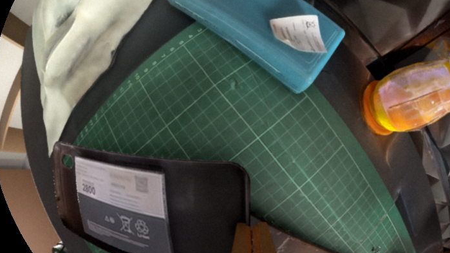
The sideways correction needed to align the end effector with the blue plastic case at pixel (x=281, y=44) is 2.1 centimeters right.
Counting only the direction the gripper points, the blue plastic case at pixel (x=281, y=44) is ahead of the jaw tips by 4.2 centimeters.
